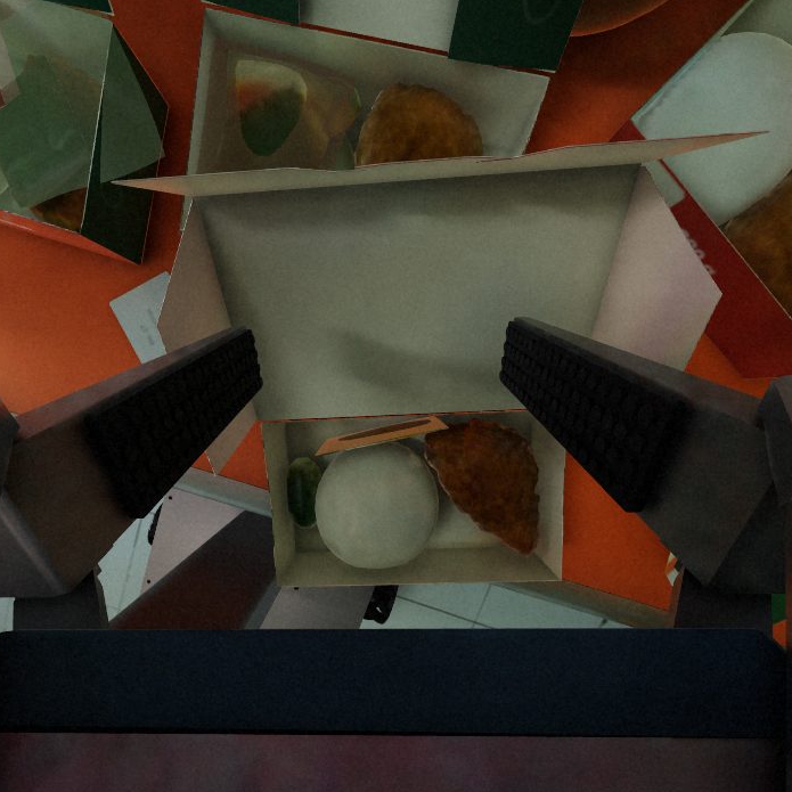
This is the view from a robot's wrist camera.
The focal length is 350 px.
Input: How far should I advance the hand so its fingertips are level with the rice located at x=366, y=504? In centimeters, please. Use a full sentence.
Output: The approach depth from the fingertips to the rice located at x=366, y=504 is about 4.1 cm.
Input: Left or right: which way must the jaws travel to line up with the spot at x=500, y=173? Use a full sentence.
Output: To bring the tool in line with the spot at x=500, y=173, nudge it right.
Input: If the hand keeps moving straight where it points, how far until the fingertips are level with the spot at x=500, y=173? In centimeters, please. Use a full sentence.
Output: The gripper's remaining advance to be level with the spot at x=500, y=173 is 4.3 cm.
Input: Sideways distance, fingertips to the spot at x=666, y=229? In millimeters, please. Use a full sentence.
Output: With respect to the gripper tips, the lateral displacement of the spot at x=666, y=229 is 108 mm right.
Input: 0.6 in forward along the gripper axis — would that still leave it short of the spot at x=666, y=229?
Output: Yes
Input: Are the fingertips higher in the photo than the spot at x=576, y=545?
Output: Yes.
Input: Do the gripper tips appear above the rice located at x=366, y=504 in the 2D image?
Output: Yes.
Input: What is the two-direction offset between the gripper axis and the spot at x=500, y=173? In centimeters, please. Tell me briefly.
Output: It's 4.8 cm right and 5.8 cm up.
